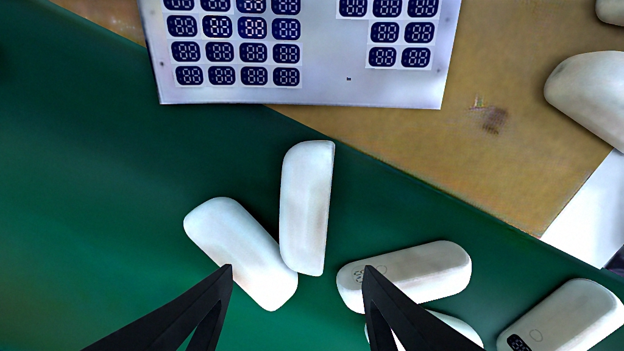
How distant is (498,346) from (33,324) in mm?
470

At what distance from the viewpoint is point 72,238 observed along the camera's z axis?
0.207m

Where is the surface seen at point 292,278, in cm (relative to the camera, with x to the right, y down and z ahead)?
(-1.6, 8.4, 18.7)

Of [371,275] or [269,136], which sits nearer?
[371,275]

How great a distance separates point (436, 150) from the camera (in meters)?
0.182

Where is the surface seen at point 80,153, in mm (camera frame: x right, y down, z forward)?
(-187, -18, 186)

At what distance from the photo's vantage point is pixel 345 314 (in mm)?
231

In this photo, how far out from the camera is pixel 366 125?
0.176 meters

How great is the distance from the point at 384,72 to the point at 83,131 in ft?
0.774

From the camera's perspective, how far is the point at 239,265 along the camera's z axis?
17.4cm

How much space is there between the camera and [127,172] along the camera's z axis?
19.0 cm

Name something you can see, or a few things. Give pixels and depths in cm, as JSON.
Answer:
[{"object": "dark blue label sheet", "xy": [368, 59], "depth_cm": 16.2}, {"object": "white capsule", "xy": [303, 190], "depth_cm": 15.8}]

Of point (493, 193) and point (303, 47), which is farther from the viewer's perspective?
point (493, 193)

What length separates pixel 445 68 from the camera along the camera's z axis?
161 mm

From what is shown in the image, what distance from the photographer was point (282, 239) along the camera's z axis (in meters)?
0.176

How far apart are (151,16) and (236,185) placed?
0.418ft

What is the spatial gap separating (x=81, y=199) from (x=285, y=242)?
7.13 inches

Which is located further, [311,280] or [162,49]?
[311,280]
